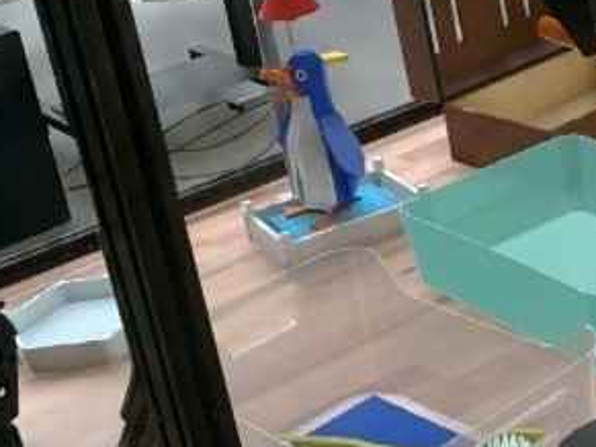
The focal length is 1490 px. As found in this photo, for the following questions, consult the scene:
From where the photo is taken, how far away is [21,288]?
1.335 meters

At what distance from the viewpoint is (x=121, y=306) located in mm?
599

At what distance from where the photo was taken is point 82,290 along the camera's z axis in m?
1.265

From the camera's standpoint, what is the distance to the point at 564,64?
146.5cm

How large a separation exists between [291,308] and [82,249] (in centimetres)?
26.5

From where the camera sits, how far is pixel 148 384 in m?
0.608

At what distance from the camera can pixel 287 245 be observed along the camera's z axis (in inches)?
48.89

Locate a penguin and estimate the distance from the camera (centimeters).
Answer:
(324, 169), 126.3 centimeters

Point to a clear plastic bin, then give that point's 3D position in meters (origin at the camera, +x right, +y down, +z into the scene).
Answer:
(418,347), at (0.081, 0.083, 0.994)

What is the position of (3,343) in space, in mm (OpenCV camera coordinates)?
(-180, 73, 928)

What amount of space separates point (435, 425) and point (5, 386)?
0.275m

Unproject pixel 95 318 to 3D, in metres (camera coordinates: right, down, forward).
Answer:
(-0.164, 0.078, 1.232)

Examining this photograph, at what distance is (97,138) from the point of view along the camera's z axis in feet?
1.806

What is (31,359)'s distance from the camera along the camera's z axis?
3.829ft
